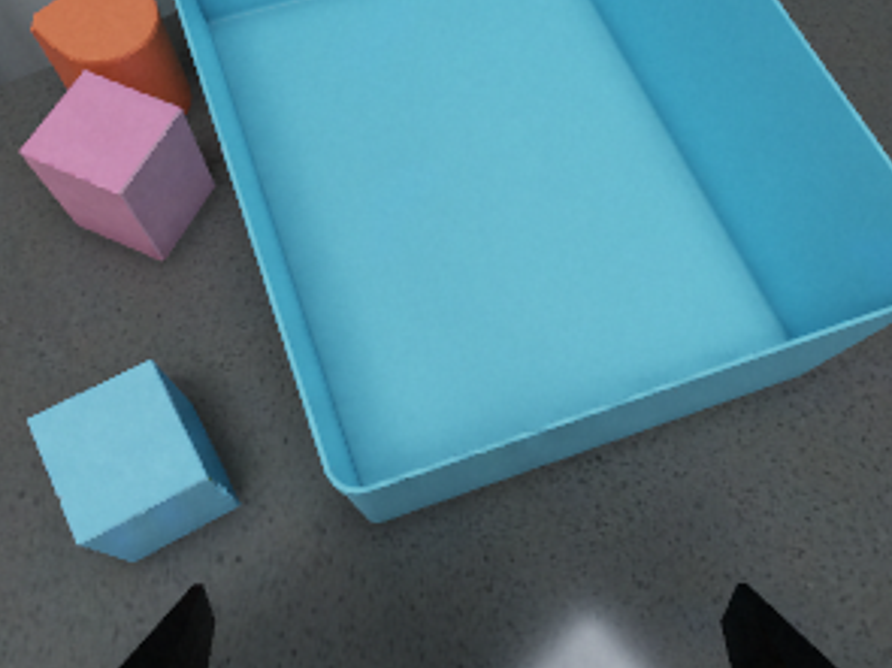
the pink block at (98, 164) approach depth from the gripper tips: 250 mm
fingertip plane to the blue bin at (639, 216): 289 mm
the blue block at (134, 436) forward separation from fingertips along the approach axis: 141 mm
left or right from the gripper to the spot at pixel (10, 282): left
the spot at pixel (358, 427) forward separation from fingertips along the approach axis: 185 mm
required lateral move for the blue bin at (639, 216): right
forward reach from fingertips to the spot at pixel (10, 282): 257 mm
